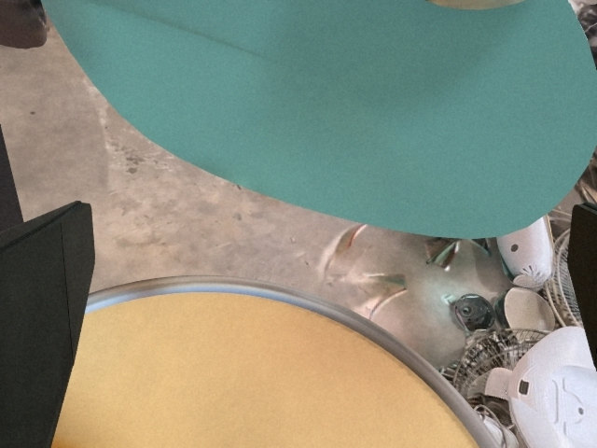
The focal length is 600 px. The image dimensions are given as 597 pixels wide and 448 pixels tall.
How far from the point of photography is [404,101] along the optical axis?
23.7 cm

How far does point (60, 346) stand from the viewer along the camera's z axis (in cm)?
9.5

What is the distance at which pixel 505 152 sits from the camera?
9.62 inches

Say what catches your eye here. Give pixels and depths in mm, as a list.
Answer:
- black hub (481,316): 1112 mm

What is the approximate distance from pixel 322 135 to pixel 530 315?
97.5 cm

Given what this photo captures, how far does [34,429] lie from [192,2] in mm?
167

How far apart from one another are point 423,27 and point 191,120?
0.102m

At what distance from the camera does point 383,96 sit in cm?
23.7

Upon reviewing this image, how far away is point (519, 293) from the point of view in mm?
1142

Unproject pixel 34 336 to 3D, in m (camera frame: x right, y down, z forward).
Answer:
(-0.038, 0.016, 0.087)

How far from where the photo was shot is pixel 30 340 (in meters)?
0.086

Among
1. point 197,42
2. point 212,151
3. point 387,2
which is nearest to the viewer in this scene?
point 387,2

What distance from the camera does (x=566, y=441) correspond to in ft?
2.861

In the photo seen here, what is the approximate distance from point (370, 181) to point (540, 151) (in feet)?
0.235

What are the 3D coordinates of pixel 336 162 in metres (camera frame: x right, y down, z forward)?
(0.017, -0.027, 0.268)

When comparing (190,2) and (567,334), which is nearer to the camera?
(190,2)

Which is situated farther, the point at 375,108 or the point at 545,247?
the point at 545,247

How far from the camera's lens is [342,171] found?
0.271 m
